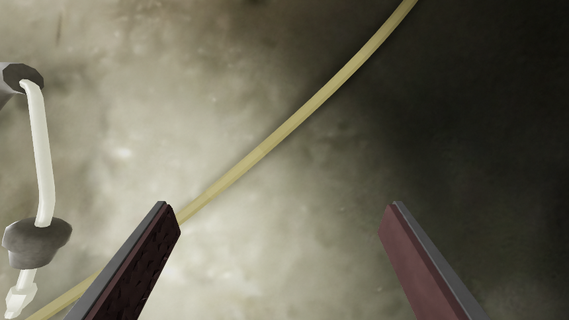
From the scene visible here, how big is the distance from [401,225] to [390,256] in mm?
18

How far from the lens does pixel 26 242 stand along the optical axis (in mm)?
144

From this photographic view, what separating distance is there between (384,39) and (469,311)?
0.707ft

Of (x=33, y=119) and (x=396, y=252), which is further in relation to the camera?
(x=33, y=119)

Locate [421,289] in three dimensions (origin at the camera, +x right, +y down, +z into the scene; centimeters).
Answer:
(4.5, 4.2, 6.7)

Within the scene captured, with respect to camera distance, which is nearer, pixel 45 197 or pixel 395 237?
pixel 395 237

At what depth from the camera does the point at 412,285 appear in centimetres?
7.2

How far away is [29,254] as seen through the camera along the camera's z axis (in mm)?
149

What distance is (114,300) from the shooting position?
59 mm

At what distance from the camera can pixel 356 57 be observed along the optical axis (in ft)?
0.644

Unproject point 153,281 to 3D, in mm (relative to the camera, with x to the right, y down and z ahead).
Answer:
(-50, 47, 77)

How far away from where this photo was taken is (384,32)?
0.198 metres

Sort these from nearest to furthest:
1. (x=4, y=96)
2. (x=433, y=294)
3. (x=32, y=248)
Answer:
(x=433, y=294) → (x=32, y=248) → (x=4, y=96)

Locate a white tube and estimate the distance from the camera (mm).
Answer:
(42, 239), 149 mm

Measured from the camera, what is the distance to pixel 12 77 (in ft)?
0.528

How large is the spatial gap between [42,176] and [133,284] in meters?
0.161

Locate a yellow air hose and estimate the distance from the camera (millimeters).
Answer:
(311, 108), 193 millimeters

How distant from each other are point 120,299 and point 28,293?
0.617 feet

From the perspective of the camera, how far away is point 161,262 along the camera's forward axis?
8.1 cm
